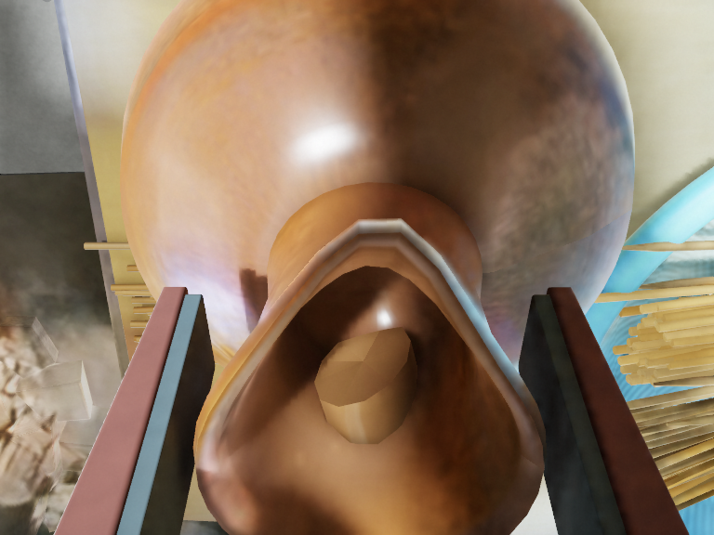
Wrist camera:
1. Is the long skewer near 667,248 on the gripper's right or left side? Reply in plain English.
It's right for the long skewer near 667,248.
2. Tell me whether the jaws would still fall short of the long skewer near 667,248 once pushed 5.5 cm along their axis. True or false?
true
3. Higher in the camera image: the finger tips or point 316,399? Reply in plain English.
The finger tips are higher in the camera image.
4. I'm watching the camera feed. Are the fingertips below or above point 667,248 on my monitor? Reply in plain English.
In the photo, the fingertips are below point 667,248.
